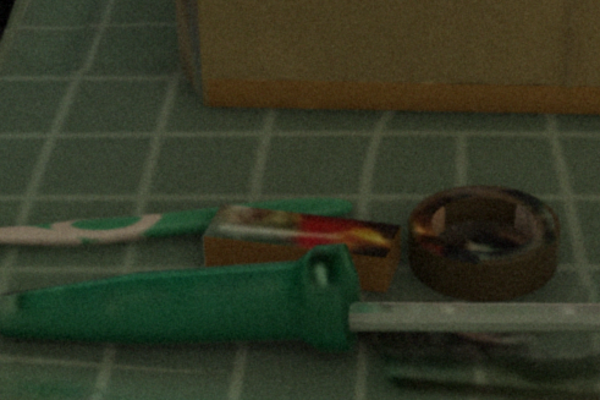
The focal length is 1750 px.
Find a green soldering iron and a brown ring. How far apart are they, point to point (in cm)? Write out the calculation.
Green soldering iron: pixel (223, 308), depth ≈ 60.0 cm
Brown ring: pixel (506, 234), depth ≈ 67.8 cm
Difference in the image plane ≈ 10.3 cm
Depth difference = 67.8 - 60.0 = 7.8 cm
Distance = sqrt(difference in the image plane^2 + depth difference^2) = sqrt(10.3^2 + 7.8^2) = 12.9 cm
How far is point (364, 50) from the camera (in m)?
0.756
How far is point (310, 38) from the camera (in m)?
0.753
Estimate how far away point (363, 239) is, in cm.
65.3
